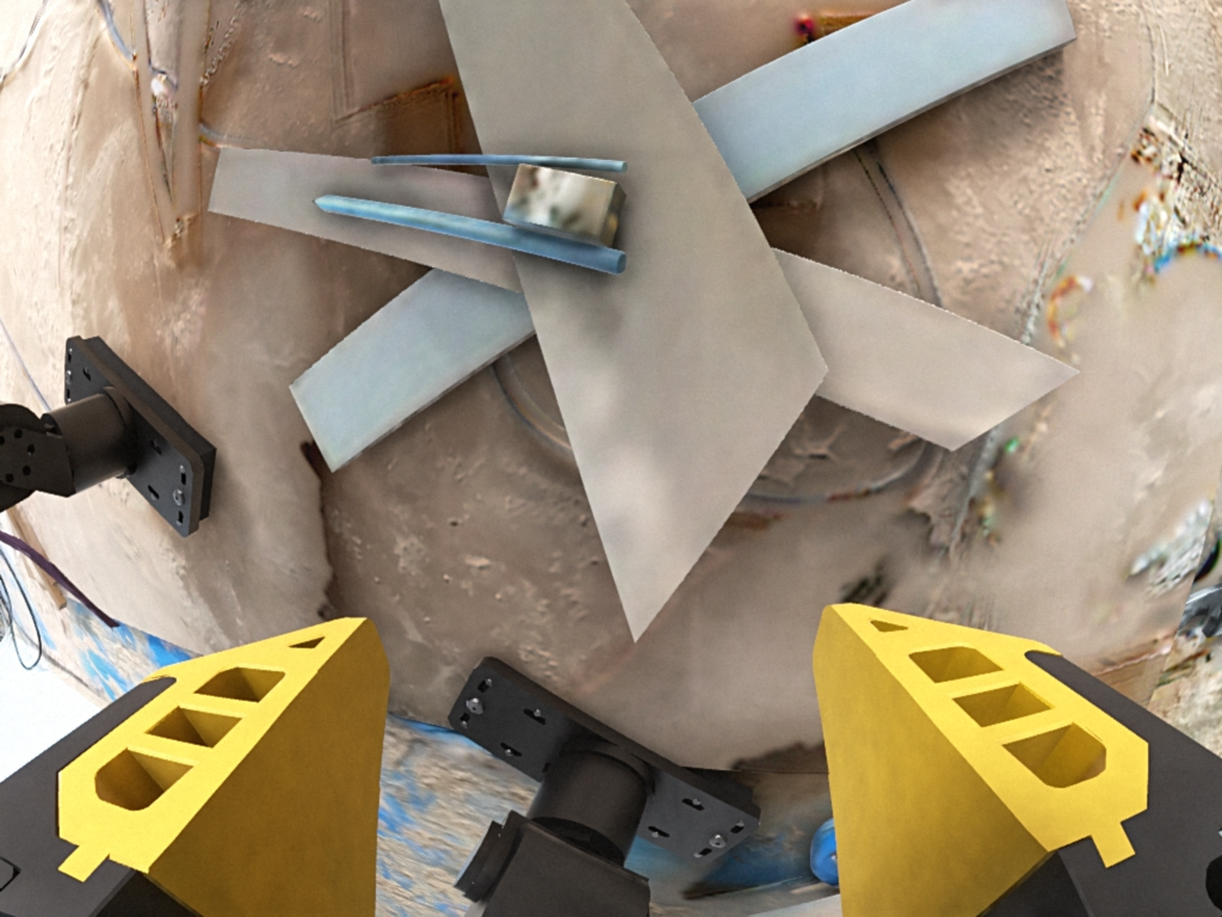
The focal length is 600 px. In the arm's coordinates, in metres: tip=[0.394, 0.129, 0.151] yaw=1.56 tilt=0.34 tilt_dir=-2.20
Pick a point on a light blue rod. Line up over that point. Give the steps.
Light blue rod: at (530, 239)
Where the gripper would land: (695, 441)
Gap right in the picture ~ -0.053 m
Gap up in the picture ~ 0.066 m
Picture right, in the arm's axes = (cos(yaw), sin(yaw)) = (cos(1.56), sin(1.56)) = (0.011, 1.000)
Picture up, in the arm's axes = (-sin(yaw), cos(yaw)) = (-1.000, 0.011)
Move = gap right * picture right + gap up * picture up = -0.053 * (0.011, 1.000) + 0.066 * (-1.000, 0.011) = (-0.067, -0.052) m
New position = tip + move = (0.394, 0.129) + (-0.067, -0.052) = (0.327, 0.077) m
Length of the move = sqrt((-0.067)**2 + (-0.052)**2) = 0.085 m
Lined up to begin with (within 0.02 m)? 0.085 >= 0.02, so no
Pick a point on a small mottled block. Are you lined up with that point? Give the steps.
Small mottled block: at (535, 188)
Where the gripper would land: (695, 441)
Gap right in the picture ~ -0.048 m
Gap up in the picture ~ 0.081 m
Picture right, in the arm's axes = (cos(yaw), sin(yaw)) = (cos(1.56), sin(1.56)) = (0.011, 1.000)
Picture up, in the arm's axes = (-sin(yaw), cos(yaw)) = (-1.000, 0.011)
Move = gap right * picture right + gap up * picture up = -0.048 * (0.011, 1.000) + 0.081 * (-1.000, 0.011) = (-0.082, -0.047) m
New position = tip + move = (0.394, 0.129) + (-0.082, -0.047) = (0.312, 0.082) m
Length of the move = sqrt((-0.082)**2 + (-0.047)**2) = 0.095 m
Lined up (within 0.02 m)? 0.095 >= 0.02, so no
